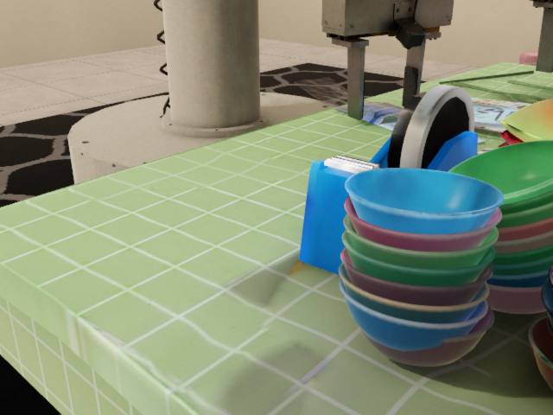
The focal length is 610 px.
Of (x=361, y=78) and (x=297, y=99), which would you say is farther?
(x=297, y=99)

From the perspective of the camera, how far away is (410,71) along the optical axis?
77.0 cm

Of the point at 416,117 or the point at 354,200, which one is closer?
the point at 354,200

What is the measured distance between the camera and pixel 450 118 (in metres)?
0.450

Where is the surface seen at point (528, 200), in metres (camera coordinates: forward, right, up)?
(0.318, 0.131, 0.004)

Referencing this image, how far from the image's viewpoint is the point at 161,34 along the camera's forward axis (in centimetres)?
109.5

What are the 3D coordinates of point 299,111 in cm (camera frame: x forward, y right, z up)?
(116.5, 4.4, 18.4)

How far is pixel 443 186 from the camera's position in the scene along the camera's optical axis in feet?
1.087

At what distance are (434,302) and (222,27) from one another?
30.04 inches

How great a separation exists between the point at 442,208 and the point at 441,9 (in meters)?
0.483

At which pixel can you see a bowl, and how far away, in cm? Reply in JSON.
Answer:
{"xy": [530, 243], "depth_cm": 32.8}

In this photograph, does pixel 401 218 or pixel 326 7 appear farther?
pixel 326 7

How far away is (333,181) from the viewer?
0.386 m

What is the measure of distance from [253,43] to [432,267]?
2.595 ft

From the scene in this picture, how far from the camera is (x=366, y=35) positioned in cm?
71.0

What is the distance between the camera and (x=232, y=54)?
978 mm

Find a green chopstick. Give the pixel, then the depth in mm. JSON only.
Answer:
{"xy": [467, 79], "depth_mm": 972}

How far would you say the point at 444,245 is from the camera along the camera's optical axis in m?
0.276

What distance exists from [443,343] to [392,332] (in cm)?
2.6
